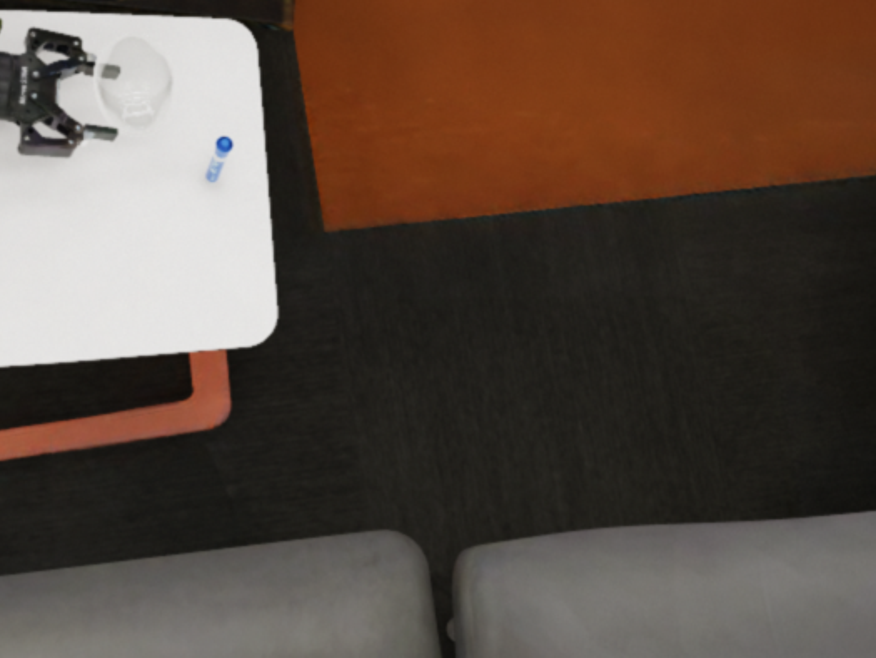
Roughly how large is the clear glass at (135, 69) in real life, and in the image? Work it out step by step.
Real size ≈ 11.2 cm
Edge pixels: (135, 33), (135, 136)
Size in pixels = 136 − 33 = 103 px
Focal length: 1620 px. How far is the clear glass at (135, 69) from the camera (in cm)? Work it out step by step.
Depth = focal length × real size ÷ size in pixels = 1620 × 11.2 ÷ 103 = 176.2 cm
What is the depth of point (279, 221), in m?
2.544
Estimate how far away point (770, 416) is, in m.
2.659
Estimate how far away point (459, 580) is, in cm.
210.9
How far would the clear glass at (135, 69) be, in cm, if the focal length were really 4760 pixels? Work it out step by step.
Depth = focal length × real size ÷ size in pixels = 4760 × 11.2 ÷ 103 = 517.6 cm
